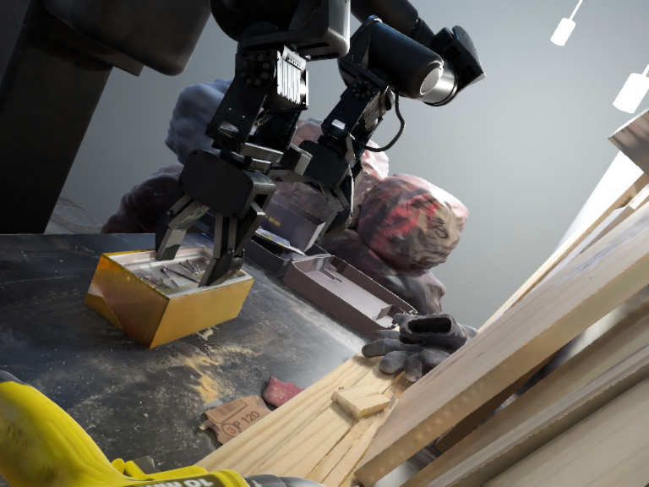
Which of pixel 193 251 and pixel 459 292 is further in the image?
pixel 459 292

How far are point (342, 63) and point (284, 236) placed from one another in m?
0.35

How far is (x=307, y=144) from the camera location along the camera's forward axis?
0.76 m

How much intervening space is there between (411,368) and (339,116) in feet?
1.15

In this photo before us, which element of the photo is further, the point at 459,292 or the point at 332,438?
the point at 459,292

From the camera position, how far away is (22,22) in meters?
0.76

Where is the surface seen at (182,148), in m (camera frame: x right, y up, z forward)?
(-0.301, 0.202, 1.152)

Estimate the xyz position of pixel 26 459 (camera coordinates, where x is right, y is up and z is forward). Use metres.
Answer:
(-0.145, -0.105, 0.263)

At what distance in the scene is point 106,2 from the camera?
0.68 metres

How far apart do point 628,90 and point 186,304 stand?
91.9 centimetres

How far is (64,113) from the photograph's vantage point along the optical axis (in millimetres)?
899

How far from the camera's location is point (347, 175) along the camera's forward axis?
0.76 meters

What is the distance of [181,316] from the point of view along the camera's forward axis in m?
0.52

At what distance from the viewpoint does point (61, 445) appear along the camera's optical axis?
0.27m

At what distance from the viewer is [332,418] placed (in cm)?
48.0

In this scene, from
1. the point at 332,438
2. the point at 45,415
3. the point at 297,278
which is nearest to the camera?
the point at 45,415

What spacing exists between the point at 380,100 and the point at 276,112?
0.23m
